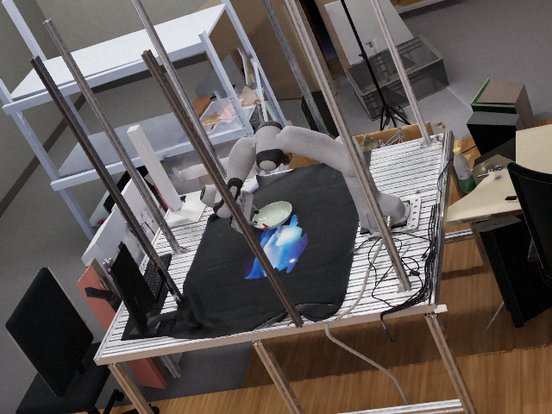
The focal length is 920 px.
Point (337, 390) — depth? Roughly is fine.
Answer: 4.3 metres
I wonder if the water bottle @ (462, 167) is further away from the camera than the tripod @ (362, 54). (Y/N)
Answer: N
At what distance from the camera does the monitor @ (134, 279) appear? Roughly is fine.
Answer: 3.9 metres
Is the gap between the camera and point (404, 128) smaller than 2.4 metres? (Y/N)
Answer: N
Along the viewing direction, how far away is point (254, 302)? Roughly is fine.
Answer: 3.8 metres
